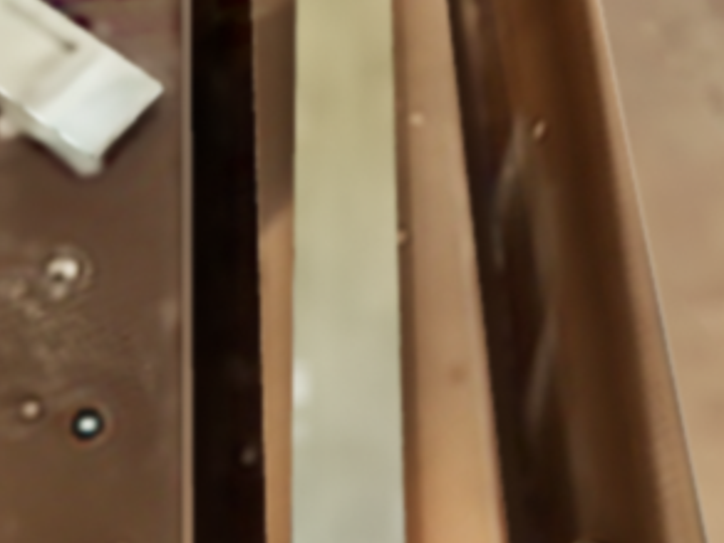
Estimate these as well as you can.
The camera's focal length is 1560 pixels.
the metal strip at pixel (x=338, y=204) range from camera (cm)	30.4
depth at the long silver strip at pixel (x=38, y=40) (cm)	32.0
distance from camera to the spot at pixel (x=326, y=169) (cm)	30.7
the spot at pixel (x=519, y=484) distance from viewpoint (cm)	30.6
the long silver strip at pixel (x=38, y=40) / the metal strip at pixel (x=338, y=204) distance (cm)	7.2
